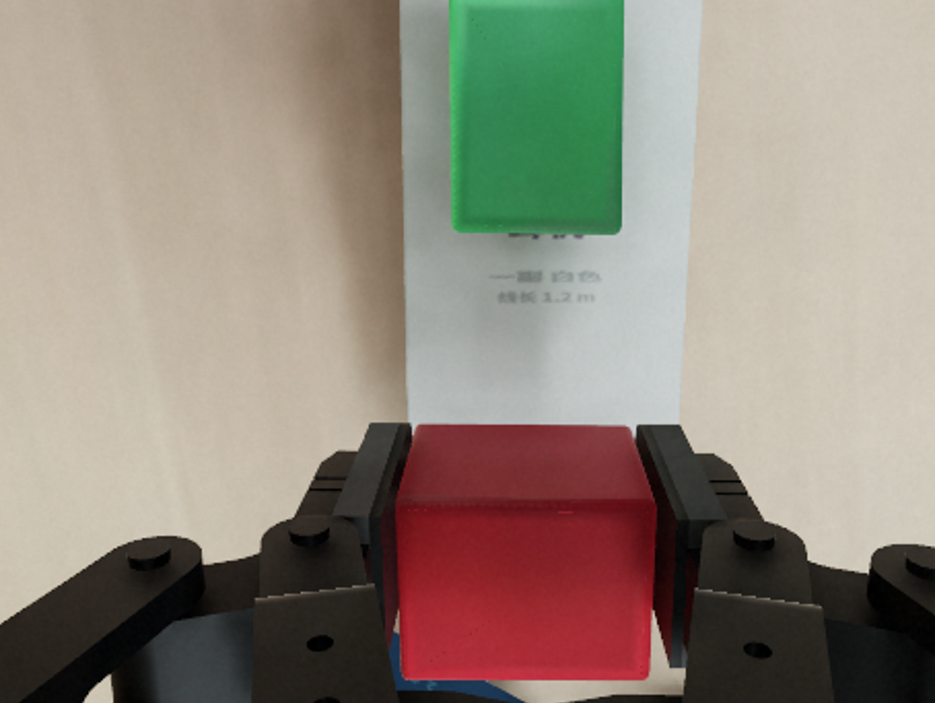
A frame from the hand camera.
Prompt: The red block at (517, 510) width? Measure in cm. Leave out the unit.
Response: 4

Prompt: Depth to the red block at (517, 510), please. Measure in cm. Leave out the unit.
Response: 14

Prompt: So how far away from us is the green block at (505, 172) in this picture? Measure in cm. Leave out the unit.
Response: 15

